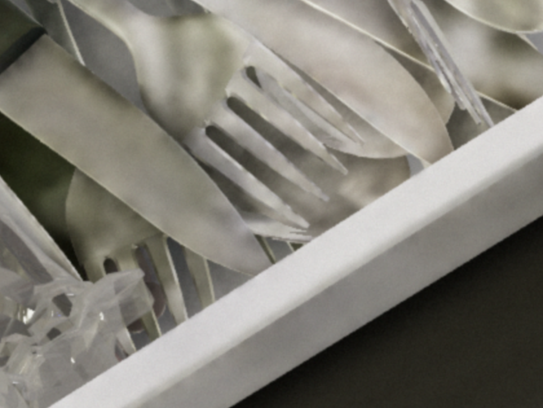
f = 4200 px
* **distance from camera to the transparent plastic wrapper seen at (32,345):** 79 cm
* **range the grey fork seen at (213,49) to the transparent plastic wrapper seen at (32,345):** 8 cm
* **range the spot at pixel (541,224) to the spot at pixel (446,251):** 2 cm
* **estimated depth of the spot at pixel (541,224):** 83 cm
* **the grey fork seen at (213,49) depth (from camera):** 84 cm
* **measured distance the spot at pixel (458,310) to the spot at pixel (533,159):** 4 cm
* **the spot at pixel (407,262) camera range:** 82 cm
